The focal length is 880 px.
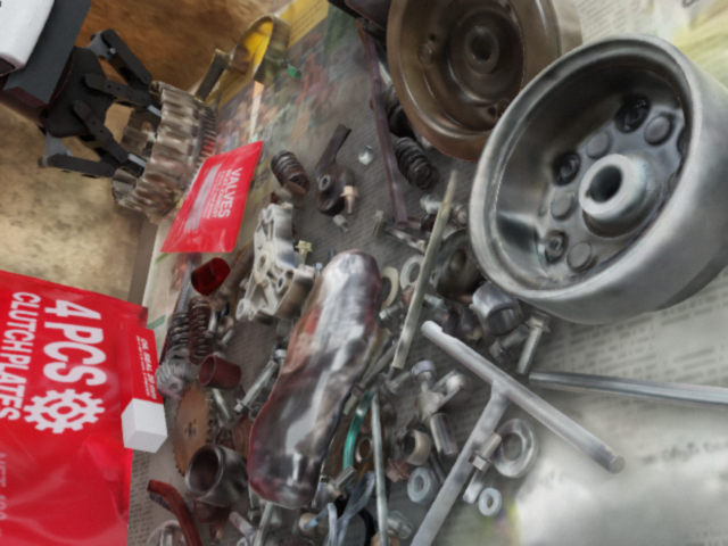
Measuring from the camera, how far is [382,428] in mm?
473

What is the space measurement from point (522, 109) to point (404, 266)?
0.476 ft

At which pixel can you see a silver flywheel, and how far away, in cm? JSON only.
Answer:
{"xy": [618, 209], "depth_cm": 34.9}

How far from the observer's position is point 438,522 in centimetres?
41.1

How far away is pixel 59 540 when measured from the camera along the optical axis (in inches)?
22.82

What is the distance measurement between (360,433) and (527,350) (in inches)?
5.01

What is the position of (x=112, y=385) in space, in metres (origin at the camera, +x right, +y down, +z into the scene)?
(-0.204, 0.091, 0.710)

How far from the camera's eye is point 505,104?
1.441 ft

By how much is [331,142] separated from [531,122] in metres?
0.27

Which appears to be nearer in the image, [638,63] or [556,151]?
[638,63]

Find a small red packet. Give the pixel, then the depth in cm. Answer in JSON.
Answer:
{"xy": [207, 204], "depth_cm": 73.0}

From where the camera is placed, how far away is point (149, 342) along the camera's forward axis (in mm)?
733

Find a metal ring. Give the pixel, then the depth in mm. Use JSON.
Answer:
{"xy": [501, 449], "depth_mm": 398}

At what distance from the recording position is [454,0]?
0.45 m

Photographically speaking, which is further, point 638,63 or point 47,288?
point 47,288

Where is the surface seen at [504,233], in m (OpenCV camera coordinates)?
(0.061, -0.017, 0.379)

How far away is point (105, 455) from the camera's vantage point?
65.2 centimetres

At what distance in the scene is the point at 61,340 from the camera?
28.36 inches

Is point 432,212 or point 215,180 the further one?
point 215,180

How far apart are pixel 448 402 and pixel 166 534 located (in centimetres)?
28.8
